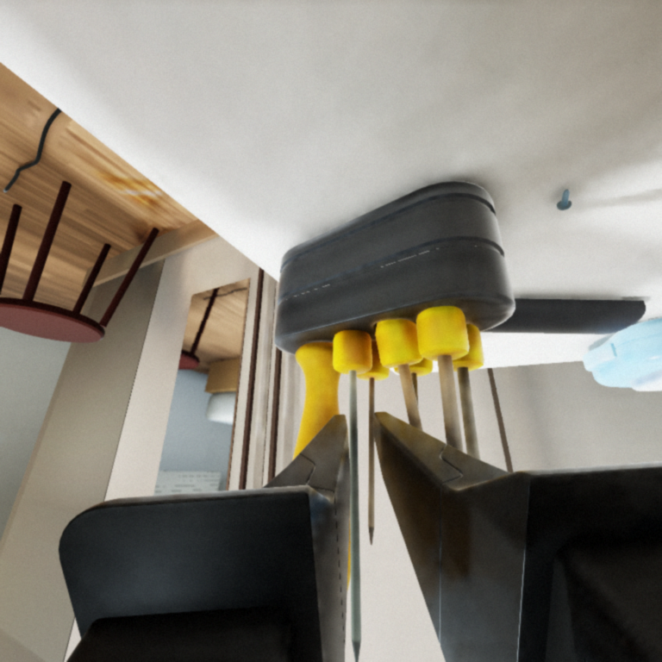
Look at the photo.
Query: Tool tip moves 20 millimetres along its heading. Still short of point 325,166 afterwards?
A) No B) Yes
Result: A
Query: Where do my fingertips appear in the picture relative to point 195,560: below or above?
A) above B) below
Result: A
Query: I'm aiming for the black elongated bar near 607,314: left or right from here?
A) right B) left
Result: A
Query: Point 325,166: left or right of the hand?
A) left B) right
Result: A
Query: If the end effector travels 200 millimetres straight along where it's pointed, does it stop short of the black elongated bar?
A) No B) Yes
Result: A
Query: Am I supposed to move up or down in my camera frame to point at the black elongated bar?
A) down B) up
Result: B
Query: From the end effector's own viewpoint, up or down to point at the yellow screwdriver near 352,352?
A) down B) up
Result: B
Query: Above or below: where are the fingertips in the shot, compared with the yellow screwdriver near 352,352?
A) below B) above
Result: A
